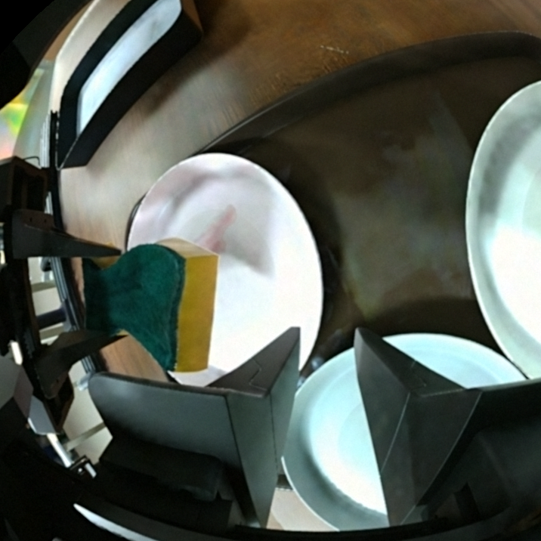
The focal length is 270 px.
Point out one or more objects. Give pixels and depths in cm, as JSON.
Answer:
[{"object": "black rectangular tray", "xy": [97, 81], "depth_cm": 28.1}]

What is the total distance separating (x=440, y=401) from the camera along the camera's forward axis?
0.124 ft

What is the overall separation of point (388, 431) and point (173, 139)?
26.4cm

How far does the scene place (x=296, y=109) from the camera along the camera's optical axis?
0.511ft

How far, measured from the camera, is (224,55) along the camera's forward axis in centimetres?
18.9

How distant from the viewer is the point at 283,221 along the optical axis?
6.76 inches

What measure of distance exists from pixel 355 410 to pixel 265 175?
16.3 cm

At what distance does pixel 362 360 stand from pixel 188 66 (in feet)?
0.950

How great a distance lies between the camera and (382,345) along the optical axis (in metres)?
0.079

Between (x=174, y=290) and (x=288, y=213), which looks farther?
(x=288, y=213)

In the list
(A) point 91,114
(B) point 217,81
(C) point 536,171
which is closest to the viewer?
(C) point 536,171

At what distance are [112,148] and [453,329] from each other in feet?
1.270

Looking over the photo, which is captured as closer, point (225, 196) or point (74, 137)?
point (225, 196)

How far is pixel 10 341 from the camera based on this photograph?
0.397 feet

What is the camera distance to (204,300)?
13.5 cm

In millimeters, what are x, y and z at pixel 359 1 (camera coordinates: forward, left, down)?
(130, -57, -215)

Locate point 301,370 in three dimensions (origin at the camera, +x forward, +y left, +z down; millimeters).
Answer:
(182, -21, 71)

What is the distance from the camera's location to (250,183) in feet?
0.591
